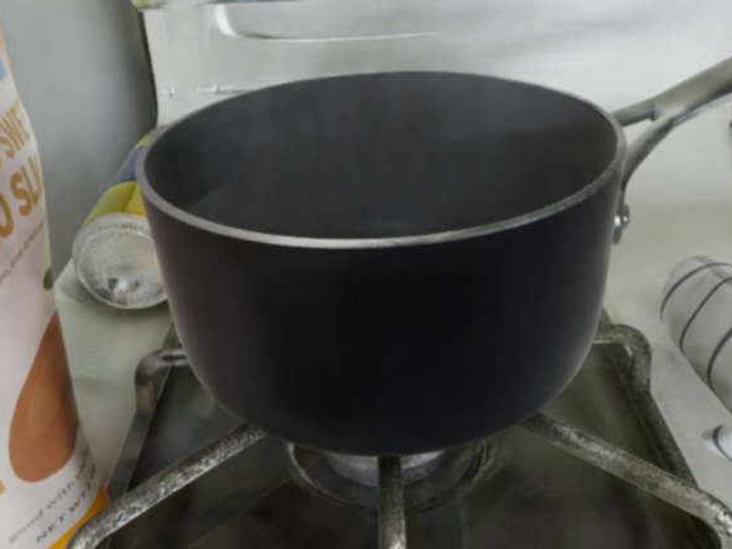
How do the dark grey pot at pixel column 445, row 197 and the grate at pixel column 725, row 525 compare, which is closer to the camera? Use a full sentence.
Between the grate at pixel column 725, row 525 and the dark grey pot at pixel column 445, row 197, the nearer to the camera turns out to be the grate.
Point column 367, row 76 farther than point column 554, row 286 by? Use a full sentence.
Subtracting the depth of point column 554, row 286 from that of point column 367, row 76 gives 11.5 cm.
Please estimate how far the dark grey pot at pixel column 445, row 197 lies from the grate at pixel column 725, row 525. Use a full sentence.
Measured in 3D, the distance from the dark grey pot at pixel column 445, row 197 to the grate at pixel column 725, row 525 is 18.5 cm.
Point column 446, row 444 and point column 345, row 516: which of them is farther from the lens? Use a full sentence.
As for point column 446, row 444 and point column 345, row 516, the farther away is point column 345, row 516.
how far is point column 367, row 76 from point column 173, row 259 in real life
Use a full sentence.
Point column 173, row 259 and point column 367, row 76 are 14.5 cm apart.
What's the depth of point column 575, row 163 in this frame? Use a full sentence.
The photo places point column 575, row 163 at a depth of 29.7 cm.
